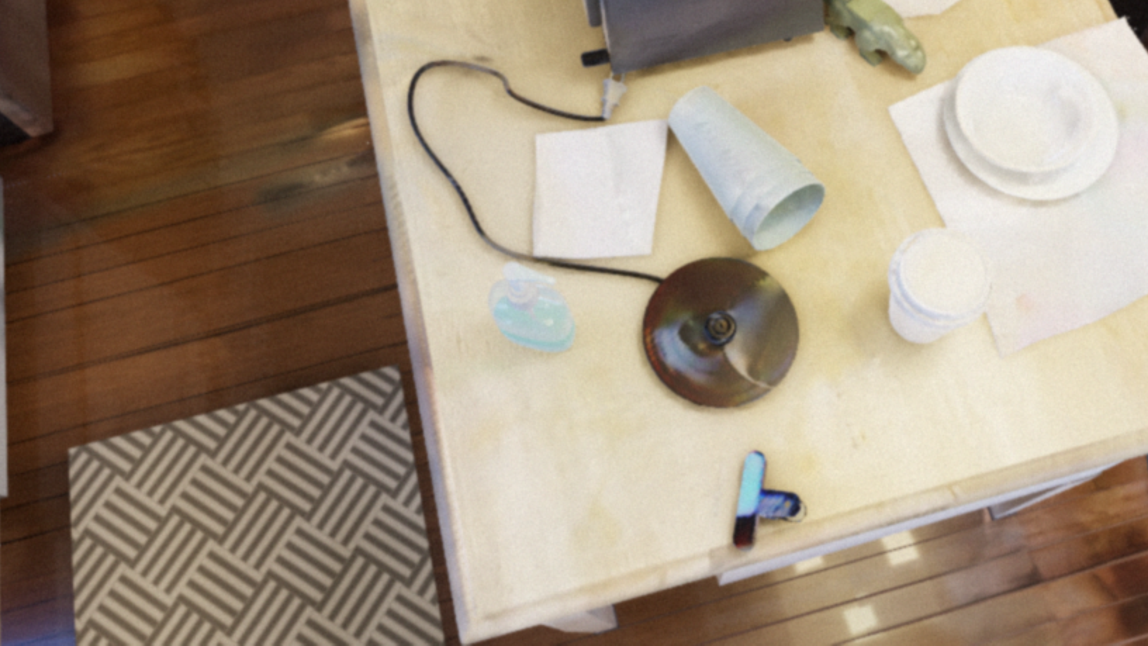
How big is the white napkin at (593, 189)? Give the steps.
Physical size ~ 12.4 cm
Edge pixels: (536, 189), (659, 189)
Size in pixels = 659 - 536 = 123 px
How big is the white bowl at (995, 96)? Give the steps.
Physical size ~ 13.8 cm
Edge pixels: (955, 109), (1098, 109)
Size in pixels = 1098 - 955 = 143 px
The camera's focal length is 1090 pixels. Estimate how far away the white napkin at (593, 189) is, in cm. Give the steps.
Depth = focal length * physical size / size in pixels = 1090 * 12.4 / 123 = 109.9 cm
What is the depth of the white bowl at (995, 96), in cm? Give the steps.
Depth = focal length * physical size / size in pixels = 1090 * 13.8 / 143 = 105.2 cm
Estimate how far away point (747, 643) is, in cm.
176.3
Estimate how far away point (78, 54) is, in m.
2.259
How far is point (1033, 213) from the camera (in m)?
1.077
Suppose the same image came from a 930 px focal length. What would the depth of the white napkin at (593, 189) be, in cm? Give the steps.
Depth = focal length * physical size / size in pixels = 930 * 12.4 / 123 = 93.8 cm
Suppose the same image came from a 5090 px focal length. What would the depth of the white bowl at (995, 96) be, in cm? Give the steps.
Depth = focal length * physical size / size in pixels = 5090 * 13.8 / 143 = 491.2 cm
